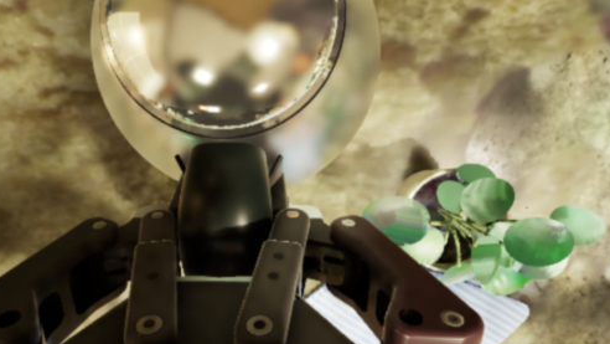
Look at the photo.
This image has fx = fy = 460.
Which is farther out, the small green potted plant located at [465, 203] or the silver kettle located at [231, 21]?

The small green potted plant

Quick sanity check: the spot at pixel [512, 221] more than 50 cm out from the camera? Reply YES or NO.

NO

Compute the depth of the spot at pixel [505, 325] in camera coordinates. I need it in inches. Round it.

17 in

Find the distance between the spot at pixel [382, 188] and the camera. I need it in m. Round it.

0.43 m

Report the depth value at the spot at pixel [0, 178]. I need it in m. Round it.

0.39 m

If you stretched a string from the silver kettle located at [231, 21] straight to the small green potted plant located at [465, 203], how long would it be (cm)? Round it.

20 cm

